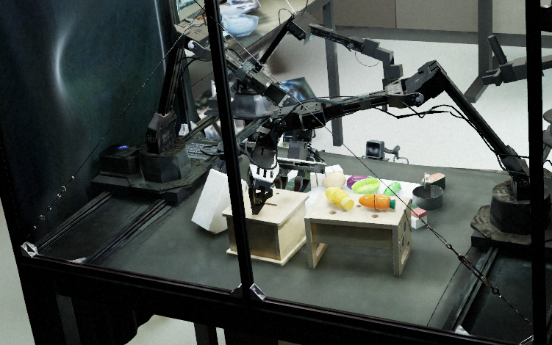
- Can you estimate how far the metal container located at [431, 204] is from the orange carrot toy located at [380, 204]?
- roughly 1.0 feet
- How far does the yellow corn toy located at [345, 202] lie from the point of view of this shot?
- roughly 6.8 feet
- What's the range from the camera to the spot at pixel [210, 109]?
- roughly 9.9 feet
- Depth estimate for the metal container located at [431, 204], please.
- roughly 7.6 feet
- Tell me the distance between the camera and the spot at pixel [492, 208].
- roughly 7.0 feet
- From the spot at pixel [512, 253], how far is the yellow corn toy located at [345, 202]?
- roughly 1.3 feet
- How far does the camera sit from the orange carrot toy located at [380, 204]?
- roughly 6.8 feet
- depth of the spot at pixel [278, 270]
- roughly 7.1 feet
